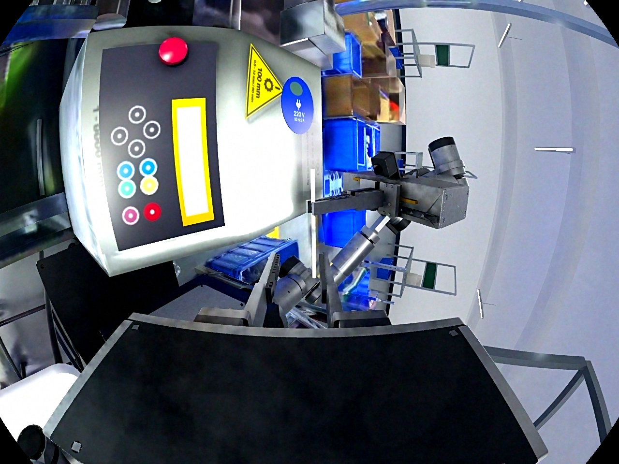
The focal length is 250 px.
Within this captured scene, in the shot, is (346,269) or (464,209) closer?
(464,209)

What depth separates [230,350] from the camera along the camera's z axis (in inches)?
3.28

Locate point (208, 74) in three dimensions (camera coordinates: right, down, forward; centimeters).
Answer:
(-7.9, -12.4, 15.7)

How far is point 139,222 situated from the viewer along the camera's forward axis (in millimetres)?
157

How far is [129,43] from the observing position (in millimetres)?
110

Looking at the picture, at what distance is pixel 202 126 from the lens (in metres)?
0.168

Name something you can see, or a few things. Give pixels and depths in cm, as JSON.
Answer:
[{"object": "long grey bar", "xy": [38, 157], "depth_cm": 18.8}]

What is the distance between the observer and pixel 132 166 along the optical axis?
14.4 cm

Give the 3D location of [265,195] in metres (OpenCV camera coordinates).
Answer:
(-0.042, -0.035, 0.232)

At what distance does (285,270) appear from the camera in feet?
2.234

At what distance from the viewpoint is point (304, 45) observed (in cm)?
20.3

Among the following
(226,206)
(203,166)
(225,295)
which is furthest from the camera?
(225,295)

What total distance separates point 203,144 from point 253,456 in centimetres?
19.2

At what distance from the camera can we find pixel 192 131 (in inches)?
6.46

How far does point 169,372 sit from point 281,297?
515 mm

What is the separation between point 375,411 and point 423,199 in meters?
0.232

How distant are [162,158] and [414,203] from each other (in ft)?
0.794

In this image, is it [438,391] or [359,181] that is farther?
[359,181]
